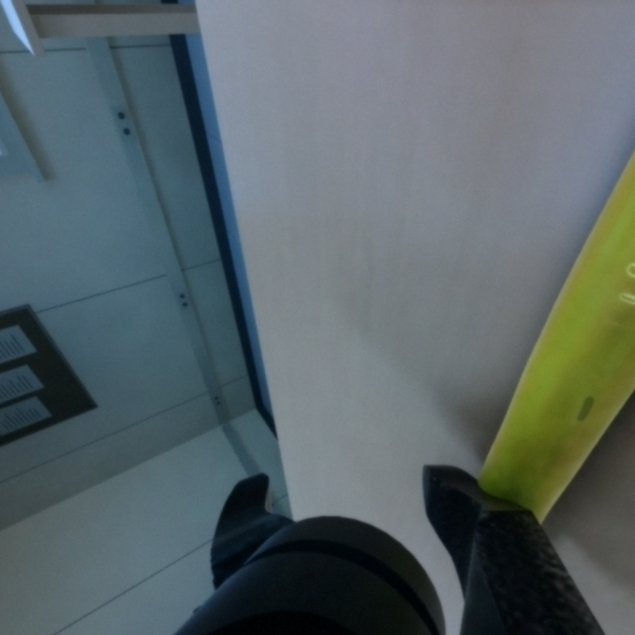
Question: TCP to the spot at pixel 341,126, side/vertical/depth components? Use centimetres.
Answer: You'd move 0.4 cm left, 7.6 cm up and 2.6 cm forward.

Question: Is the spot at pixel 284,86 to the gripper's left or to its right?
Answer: Should be left.

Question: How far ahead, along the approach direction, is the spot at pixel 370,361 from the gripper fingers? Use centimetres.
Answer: 3.7 cm.

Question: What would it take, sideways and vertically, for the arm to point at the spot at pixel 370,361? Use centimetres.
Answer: Needs 0.4 cm right and 1.4 cm up to point at the spot at pixel 370,361.

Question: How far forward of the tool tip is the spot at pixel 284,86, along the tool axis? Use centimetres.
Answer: The spot at pixel 284,86: 4.4 cm.

